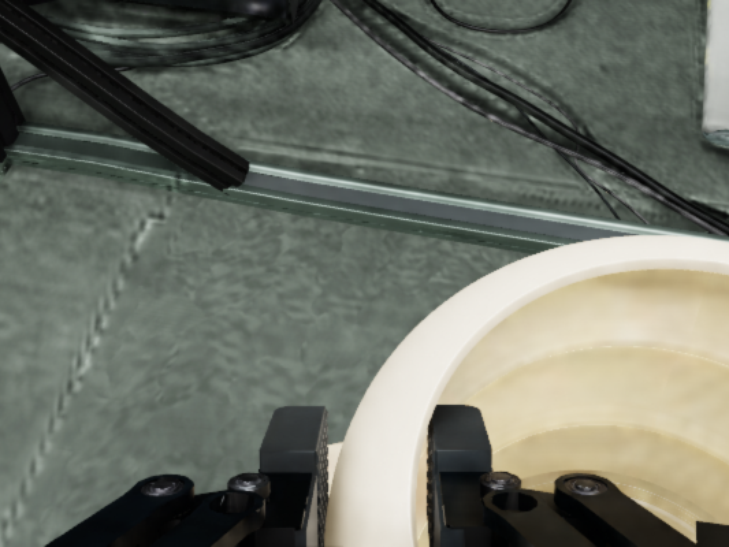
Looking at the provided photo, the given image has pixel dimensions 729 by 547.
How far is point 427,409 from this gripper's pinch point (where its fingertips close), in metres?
0.017

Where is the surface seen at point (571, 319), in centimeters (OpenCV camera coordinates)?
(3.8, 0.8, 16.2)

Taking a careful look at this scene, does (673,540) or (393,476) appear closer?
(673,540)

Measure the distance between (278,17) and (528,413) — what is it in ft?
3.846

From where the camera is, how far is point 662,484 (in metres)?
0.210

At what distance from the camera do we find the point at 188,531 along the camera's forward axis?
96 millimetres

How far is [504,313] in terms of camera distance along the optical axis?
5.18 inches

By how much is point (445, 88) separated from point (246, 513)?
3.944 feet

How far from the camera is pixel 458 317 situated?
0.133 m

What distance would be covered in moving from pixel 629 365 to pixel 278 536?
4.06 inches

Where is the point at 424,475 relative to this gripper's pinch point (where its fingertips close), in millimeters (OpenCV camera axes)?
(10, 12, 44)

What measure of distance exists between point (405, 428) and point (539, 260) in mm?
37

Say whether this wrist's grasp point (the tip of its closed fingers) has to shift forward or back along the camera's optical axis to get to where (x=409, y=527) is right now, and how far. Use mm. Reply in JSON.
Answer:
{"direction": "back", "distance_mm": 22}

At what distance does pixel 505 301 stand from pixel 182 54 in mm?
1244

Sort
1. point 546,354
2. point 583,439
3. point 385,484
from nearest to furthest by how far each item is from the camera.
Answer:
point 385,484, point 546,354, point 583,439

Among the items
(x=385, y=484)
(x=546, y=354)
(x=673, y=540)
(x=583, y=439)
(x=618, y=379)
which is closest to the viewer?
(x=673, y=540)

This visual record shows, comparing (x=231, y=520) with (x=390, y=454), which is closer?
(x=231, y=520)

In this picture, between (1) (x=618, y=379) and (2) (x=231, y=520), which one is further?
(1) (x=618, y=379)

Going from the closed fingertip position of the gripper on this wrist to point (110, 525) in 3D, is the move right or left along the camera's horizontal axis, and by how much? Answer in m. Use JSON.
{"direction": "left", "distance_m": 0.030}

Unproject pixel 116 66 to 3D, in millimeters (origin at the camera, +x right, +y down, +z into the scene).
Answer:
(-363, -304, 1304)

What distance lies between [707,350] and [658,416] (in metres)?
0.031

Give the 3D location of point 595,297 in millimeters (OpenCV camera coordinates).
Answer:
(42, 4, 160)

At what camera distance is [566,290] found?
158 mm

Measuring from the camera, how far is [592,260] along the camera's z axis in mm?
136

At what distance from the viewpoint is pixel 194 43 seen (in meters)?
1.308

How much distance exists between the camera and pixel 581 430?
0.684 feet

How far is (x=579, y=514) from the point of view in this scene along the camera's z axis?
102 mm
